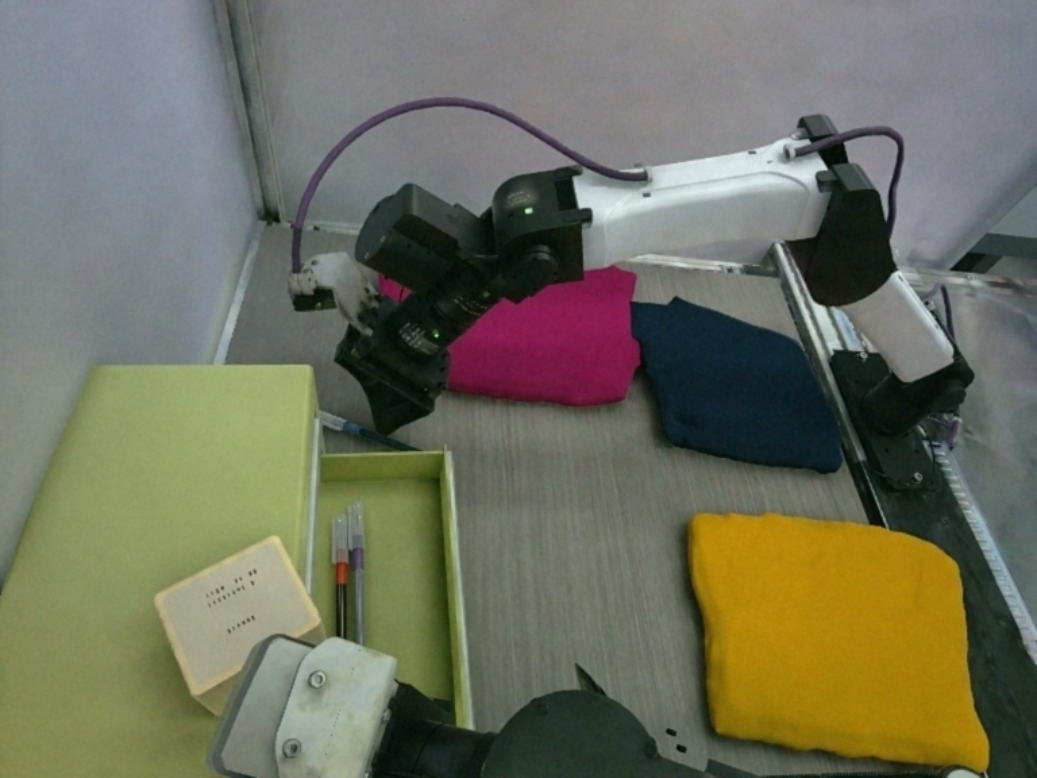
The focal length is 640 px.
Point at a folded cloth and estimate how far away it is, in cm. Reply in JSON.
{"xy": [893, 626], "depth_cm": 60.9}
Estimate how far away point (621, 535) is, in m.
0.648
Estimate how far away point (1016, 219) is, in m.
1.121
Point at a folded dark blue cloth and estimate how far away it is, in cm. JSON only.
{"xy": [697, 377], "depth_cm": 75.3}
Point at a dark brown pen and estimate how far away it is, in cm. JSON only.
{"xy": [340, 572], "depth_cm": 53.4}
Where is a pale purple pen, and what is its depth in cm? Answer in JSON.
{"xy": [362, 642], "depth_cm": 50.7}
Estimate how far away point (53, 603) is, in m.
0.365
